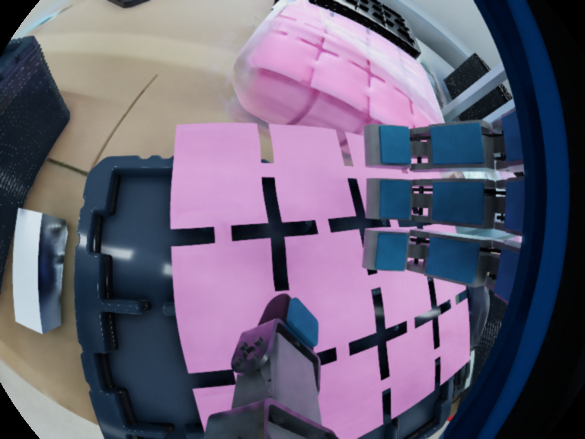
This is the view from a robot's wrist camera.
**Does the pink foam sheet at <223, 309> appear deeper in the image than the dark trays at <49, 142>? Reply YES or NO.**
NO.

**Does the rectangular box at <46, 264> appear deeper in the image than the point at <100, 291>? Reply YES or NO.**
YES.

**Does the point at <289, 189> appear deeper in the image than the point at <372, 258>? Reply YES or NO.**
YES.

